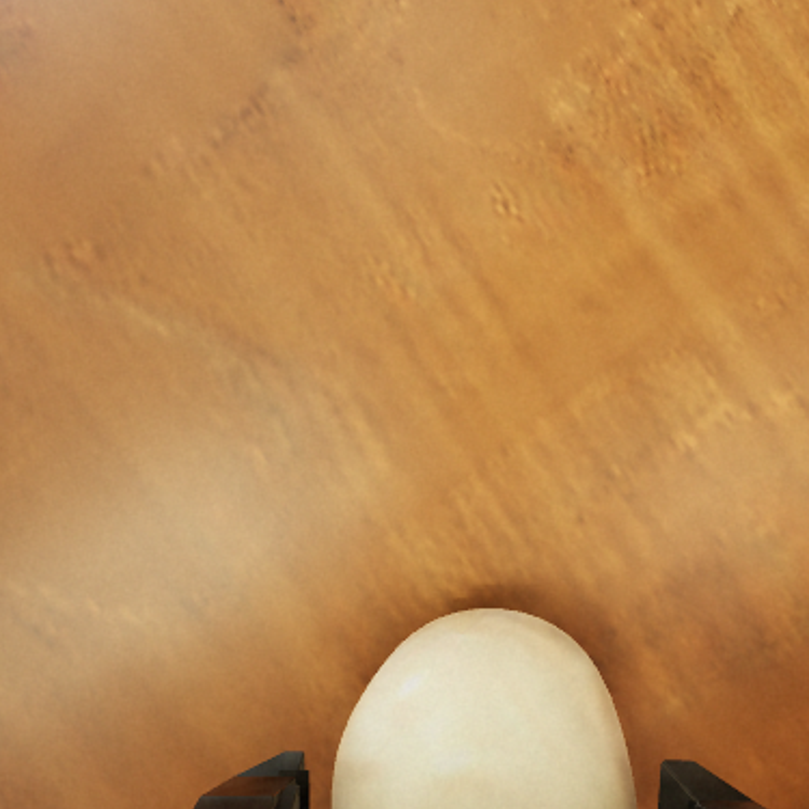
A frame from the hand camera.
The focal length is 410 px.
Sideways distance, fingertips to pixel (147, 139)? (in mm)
Left: 66 mm
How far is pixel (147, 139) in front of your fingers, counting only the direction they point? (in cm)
1.7 cm
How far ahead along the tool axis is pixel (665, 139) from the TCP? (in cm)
1.6 cm
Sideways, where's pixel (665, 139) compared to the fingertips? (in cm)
Right: 3.8 cm
